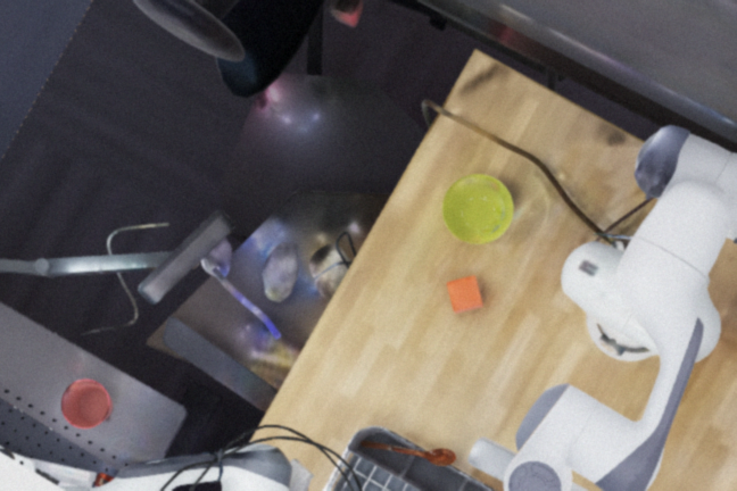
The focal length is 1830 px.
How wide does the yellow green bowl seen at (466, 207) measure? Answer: about 0.12 m
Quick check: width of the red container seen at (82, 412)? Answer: about 0.09 m
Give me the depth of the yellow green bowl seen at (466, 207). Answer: about 3.19 m
